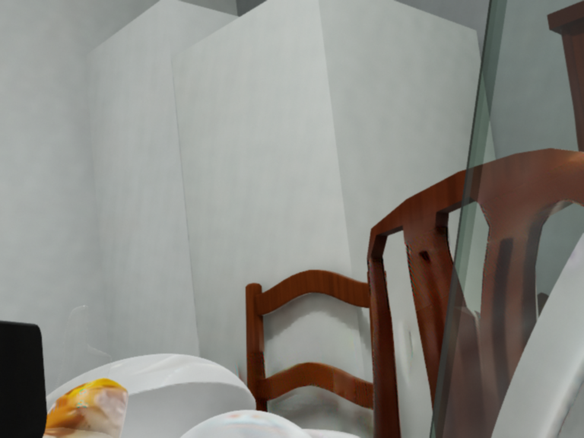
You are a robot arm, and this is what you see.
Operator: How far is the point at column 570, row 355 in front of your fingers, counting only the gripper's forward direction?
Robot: Around 1.7 cm to go.
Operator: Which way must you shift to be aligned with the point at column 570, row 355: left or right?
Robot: Pretty sure it's right.
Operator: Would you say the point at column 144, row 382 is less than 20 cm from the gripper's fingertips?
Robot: no
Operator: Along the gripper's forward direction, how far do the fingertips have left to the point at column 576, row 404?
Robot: Close to 1.6 cm.
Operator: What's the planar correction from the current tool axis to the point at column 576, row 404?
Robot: It's 4.0 cm right and 1.2 cm down in the gripper's frame.
